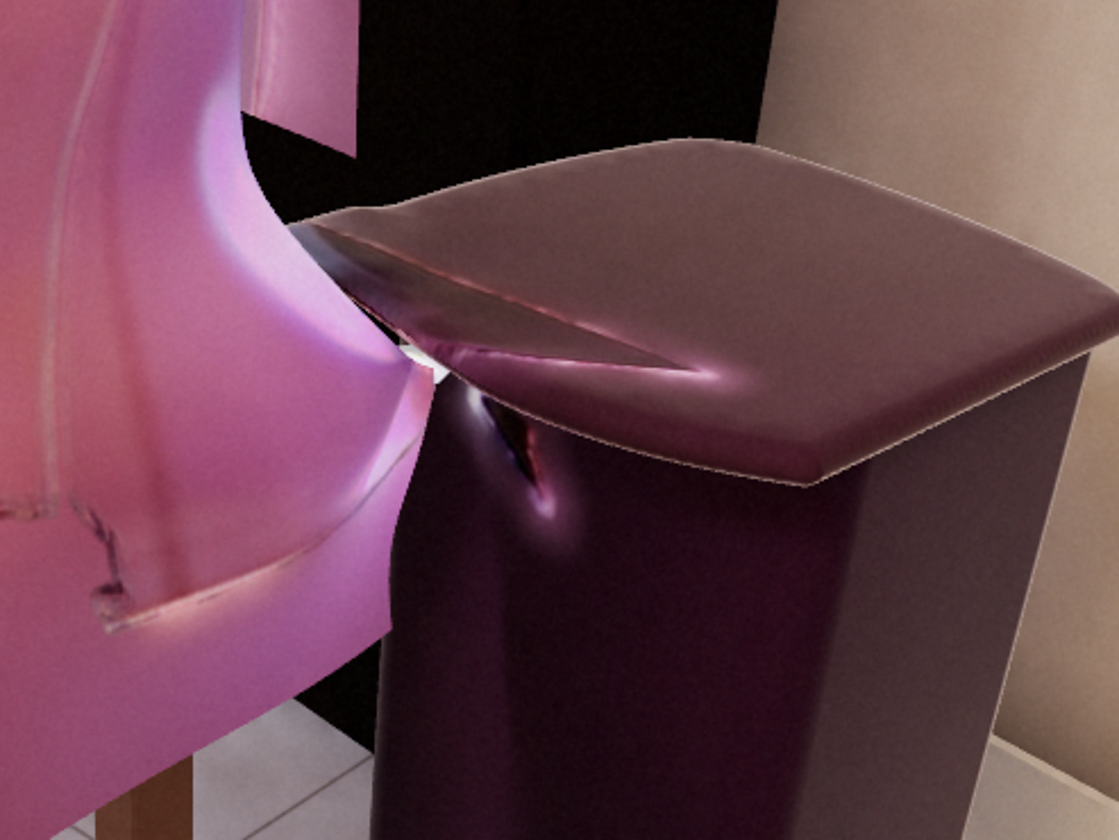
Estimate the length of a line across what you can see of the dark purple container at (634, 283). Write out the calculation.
True span: about 30.8 cm
Edge pixels: (340, 210), (1025, 381)
Span in the image = sqrt((1025 - 340)^2 + (381 - 210)^2) = 706 px
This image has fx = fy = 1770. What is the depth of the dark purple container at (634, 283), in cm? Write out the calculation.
Depth = focal length * true span / span in the image = 1770 * 30.8 / 706 = 77.2 cm
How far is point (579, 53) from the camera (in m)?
1.02
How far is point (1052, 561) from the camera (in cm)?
116.5
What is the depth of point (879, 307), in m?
0.78
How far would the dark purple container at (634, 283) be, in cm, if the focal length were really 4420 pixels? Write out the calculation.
Depth = focal length * true span / span in the image = 4420 * 30.8 / 706 = 192.8 cm
